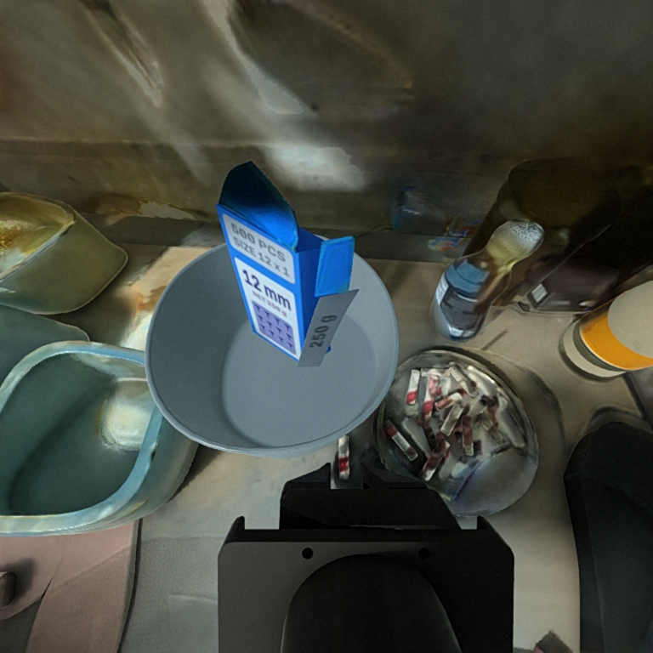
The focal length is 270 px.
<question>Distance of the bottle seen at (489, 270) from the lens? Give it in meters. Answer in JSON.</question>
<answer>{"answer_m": 0.19}</answer>
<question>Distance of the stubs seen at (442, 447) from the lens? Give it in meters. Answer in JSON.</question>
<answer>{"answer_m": 0.20}</answer>
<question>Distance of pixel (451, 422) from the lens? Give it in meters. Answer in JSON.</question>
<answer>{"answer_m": 0.20}</answer>
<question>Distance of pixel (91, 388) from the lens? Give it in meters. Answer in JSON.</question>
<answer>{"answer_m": 0.20}</answer>
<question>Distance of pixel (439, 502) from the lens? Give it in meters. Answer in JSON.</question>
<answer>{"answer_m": 0.11}</answer>
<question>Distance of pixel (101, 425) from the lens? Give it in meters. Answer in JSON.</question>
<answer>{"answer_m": 0.20}</answer>
